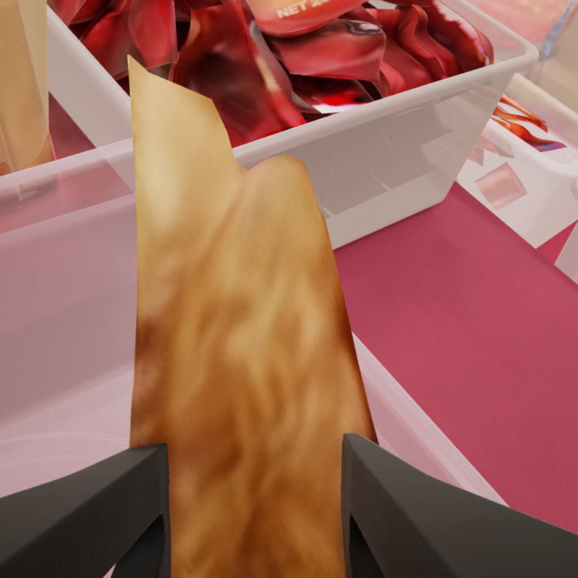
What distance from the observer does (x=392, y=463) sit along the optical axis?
0.086 meters

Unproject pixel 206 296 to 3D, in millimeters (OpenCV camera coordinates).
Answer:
(-12, 1, 98)

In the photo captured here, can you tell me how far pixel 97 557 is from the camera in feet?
0.231

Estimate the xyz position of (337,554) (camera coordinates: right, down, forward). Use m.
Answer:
(0.009, 0.049, 0.124)

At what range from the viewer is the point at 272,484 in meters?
0.123

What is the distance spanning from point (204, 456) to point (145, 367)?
2.5 cm

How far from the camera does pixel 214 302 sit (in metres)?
0.102

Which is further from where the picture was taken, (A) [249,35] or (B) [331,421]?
(A) [249,35]

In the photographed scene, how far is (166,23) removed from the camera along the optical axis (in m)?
0.348

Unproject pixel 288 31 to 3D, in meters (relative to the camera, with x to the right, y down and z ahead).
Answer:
(0.000, -0.142, 0.369)

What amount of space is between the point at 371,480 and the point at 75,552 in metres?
0.034

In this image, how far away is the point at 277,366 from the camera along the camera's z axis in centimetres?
12.0

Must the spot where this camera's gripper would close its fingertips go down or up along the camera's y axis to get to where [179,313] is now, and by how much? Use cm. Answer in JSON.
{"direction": "up", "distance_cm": 2.7}

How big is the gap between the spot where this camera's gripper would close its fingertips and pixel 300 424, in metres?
0.014

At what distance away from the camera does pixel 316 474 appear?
12.7 centimetres

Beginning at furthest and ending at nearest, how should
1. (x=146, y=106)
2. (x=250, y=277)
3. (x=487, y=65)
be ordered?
(x=487, y=65) > (x=250, y=277) > (x=146, y=106)

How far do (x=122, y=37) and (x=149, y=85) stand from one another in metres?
0.348

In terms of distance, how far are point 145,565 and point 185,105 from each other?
0.214 ft

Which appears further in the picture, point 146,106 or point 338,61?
point 338,61

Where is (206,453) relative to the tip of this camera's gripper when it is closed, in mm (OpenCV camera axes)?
(-9, -4, -5)

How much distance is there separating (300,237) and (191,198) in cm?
4.4

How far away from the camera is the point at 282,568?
123 millimetres

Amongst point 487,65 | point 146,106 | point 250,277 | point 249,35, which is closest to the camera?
point 146,106

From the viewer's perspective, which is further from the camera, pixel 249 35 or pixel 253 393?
pixel 249 35

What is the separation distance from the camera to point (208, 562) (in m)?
0.114

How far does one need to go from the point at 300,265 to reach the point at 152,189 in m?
0.049

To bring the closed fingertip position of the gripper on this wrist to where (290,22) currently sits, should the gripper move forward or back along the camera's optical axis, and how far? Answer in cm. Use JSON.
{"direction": "forward", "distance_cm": 26.4}
